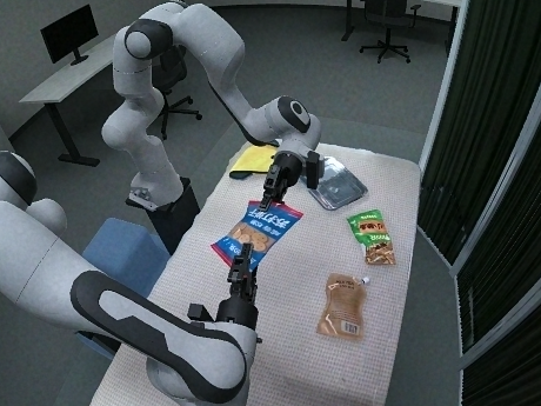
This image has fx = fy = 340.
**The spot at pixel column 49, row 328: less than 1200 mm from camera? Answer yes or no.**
no

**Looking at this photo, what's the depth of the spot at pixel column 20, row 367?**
1503 mm

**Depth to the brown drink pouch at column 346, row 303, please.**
836 mm

